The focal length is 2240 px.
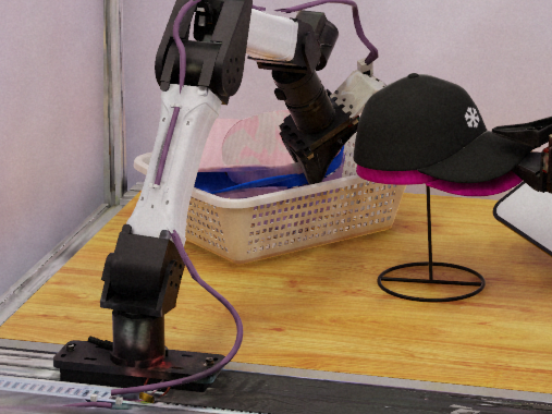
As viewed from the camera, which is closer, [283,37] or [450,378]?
[450,378]

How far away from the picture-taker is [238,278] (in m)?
3.03

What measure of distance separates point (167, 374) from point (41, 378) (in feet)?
0.55

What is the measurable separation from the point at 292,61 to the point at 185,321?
0.37 meters

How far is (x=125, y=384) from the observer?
2668mm

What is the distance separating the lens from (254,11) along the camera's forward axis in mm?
2808

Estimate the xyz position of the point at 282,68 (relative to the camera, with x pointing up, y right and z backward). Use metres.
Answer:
(0.185, 0.009, -2.980)

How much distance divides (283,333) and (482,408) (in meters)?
0.33

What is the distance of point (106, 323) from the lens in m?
2.87

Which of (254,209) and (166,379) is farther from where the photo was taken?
(254,209)

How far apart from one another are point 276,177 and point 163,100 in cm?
41.7

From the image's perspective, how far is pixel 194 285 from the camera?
9.848 feet

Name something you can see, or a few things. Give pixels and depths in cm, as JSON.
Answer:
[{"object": "black wire hat stand", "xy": [381, 278], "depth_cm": 301.6}, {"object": "white plastic basket", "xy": [231, 212], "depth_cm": 302.4}]

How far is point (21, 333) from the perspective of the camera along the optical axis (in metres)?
2.84

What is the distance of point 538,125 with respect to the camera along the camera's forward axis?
2.87m

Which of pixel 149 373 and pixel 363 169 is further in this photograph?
pixel 363 169

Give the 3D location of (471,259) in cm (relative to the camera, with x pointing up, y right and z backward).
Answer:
(-7.3, 27.1, -309.8)

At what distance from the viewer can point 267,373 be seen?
9.003 feet
